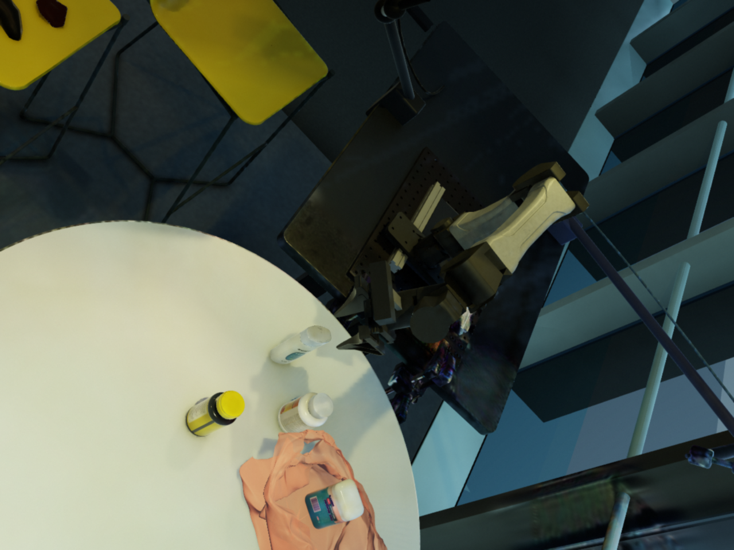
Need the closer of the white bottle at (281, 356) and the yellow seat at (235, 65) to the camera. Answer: The white bottle
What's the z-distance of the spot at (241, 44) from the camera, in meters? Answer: ~2.22 meters
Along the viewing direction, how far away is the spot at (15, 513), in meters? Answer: ~1.10 meters
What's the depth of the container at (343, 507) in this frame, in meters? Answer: ~1.30 meters
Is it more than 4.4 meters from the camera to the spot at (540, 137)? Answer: No
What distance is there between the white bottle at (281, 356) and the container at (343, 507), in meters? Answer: ~0.27 meters
